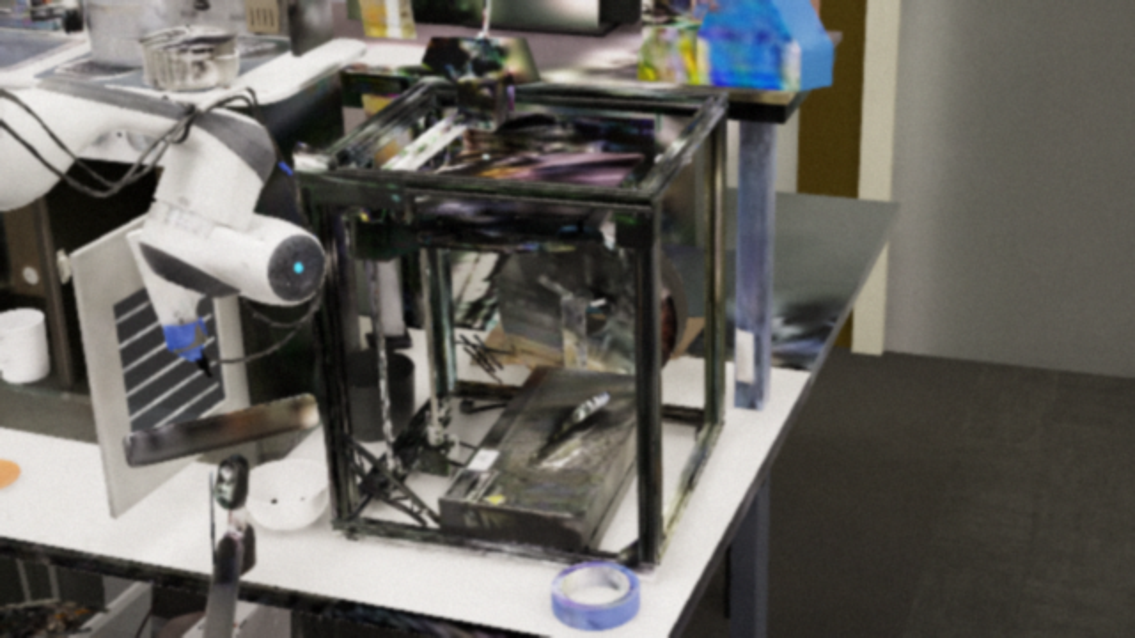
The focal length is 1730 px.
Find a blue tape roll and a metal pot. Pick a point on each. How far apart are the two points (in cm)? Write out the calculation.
Blue tape roll: at (598, 576), depth ~ 201.5 cm
Metal pot: at (199, 68), depth ~ 208.5 cm
Offset in the image plane ~ 76.9 cm
Depth offset = 208.5 - 201.5 = 7.0 cm
Total distance = sqrt(offset in the image plane**2 + depth offset**2) = sqrt(76.9**2 + 7.0**2) = 77.2 cm
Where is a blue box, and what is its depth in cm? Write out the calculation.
Position in the image: (790, 32)
Edge pixels: (697, 46), (833, 46)
Apparent size = 833 - 697 = 136 px
True size ~ 17.1 cm
Distance from the camera = focal length * true size / apparent size = 1730 * 17.1 / 136 = 217.5 cm
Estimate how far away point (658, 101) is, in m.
2.183
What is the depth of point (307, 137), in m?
2.273
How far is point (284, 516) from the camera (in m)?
2.128
